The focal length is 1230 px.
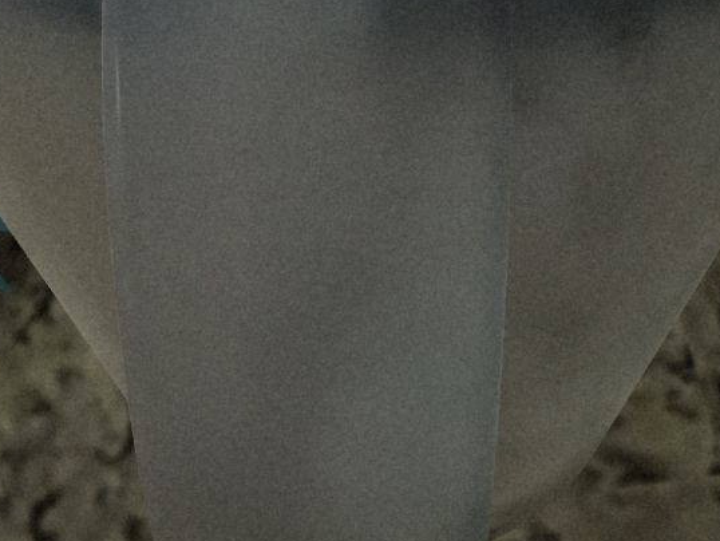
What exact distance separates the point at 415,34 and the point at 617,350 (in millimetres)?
134

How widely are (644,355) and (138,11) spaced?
16.5cm

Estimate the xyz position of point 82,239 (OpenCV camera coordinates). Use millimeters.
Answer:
(-36, -4, 159)

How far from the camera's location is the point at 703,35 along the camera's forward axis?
115 millimetres

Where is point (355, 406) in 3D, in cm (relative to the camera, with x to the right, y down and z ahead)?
(0.0, 0.9, 8.1)

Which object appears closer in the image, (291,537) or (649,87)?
(291,537)

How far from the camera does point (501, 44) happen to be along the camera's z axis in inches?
2.95

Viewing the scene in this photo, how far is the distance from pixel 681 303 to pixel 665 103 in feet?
0.306

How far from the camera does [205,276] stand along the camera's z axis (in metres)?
0.077

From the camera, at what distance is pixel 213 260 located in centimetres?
7.7

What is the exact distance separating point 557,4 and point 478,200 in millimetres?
34

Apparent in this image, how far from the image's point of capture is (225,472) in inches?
3.33

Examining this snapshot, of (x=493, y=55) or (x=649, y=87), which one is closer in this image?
(x=493, y=55)

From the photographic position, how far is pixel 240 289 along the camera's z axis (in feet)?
0.254

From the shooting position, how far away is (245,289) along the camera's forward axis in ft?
0.254

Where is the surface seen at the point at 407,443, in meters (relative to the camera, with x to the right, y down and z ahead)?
(0.003, 0.012, 0.082)

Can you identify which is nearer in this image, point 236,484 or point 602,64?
point 236,484

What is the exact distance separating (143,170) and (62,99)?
52 millimetres

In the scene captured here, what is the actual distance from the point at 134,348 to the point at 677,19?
2.35 inches

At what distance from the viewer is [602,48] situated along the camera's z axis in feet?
0.362

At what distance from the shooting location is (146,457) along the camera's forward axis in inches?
3.33
